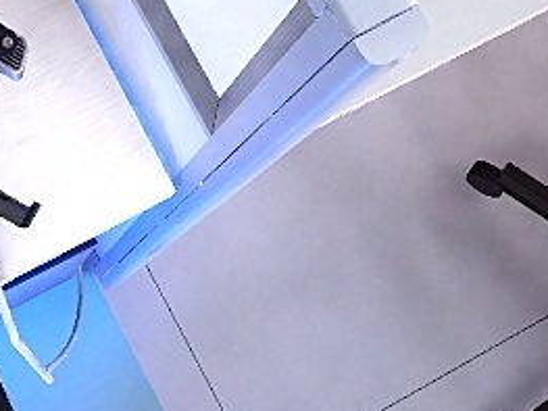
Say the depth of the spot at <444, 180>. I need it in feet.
6.1
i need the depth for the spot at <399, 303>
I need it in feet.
6.0
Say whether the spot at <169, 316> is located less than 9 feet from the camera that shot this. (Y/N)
Y.
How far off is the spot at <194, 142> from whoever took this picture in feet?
3.0
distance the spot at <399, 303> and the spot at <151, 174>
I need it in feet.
2.9
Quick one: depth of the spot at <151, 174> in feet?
3.3
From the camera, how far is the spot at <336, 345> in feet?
5.9
